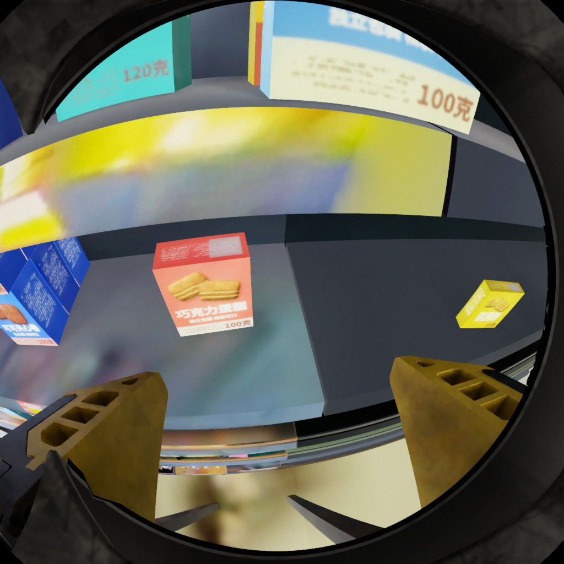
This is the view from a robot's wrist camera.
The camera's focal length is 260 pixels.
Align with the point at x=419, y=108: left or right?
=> right
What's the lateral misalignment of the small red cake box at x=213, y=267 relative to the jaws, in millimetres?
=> 52 millimetres left
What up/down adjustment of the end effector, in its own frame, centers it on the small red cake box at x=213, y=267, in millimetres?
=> 13 millimetres down
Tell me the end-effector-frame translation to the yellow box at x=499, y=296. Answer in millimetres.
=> 294 millimetres right, 57 millimetres down, 145 millimetres forward
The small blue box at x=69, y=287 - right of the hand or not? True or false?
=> false
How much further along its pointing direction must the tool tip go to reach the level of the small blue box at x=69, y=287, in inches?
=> 8.2 inches
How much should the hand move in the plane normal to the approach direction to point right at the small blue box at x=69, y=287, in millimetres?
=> 299 millimetres left, 63 millimetres down
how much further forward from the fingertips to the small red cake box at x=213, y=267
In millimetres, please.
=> 143 millimetres
